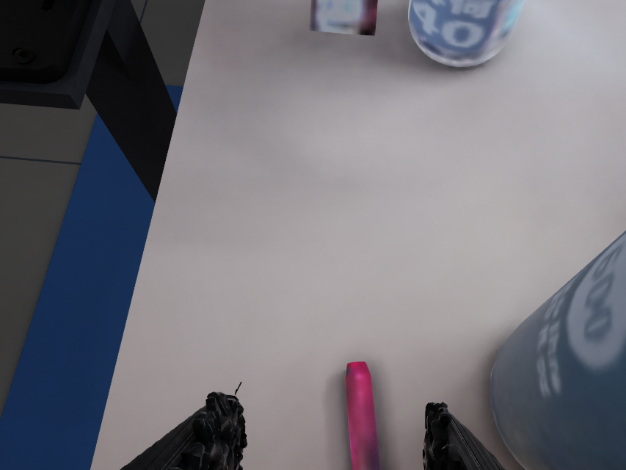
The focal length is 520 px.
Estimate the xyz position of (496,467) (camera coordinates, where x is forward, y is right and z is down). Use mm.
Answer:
(68, 24, 31)

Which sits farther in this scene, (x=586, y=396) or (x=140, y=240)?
(x=140, y=240)

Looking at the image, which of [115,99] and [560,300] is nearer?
[560,300]

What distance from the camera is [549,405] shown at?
0.507 ft

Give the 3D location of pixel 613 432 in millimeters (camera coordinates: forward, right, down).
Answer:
(123, 72, 47)

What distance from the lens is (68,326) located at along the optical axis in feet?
3.175

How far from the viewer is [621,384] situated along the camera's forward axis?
0.371 ft

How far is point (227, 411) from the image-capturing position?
8.5cm

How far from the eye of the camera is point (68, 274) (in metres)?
1.007

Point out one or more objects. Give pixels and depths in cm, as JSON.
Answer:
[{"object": "pen", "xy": [360, 385], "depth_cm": 20.9}]

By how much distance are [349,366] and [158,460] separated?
15.4 centimetres

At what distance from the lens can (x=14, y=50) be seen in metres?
0.260

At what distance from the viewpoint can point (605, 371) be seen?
0.119 meters

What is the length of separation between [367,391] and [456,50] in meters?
0.180

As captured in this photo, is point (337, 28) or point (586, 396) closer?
point (586, 396)

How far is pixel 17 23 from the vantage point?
0.266 metres

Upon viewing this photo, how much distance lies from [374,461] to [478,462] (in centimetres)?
14.1

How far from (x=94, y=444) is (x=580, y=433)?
0.917 meters
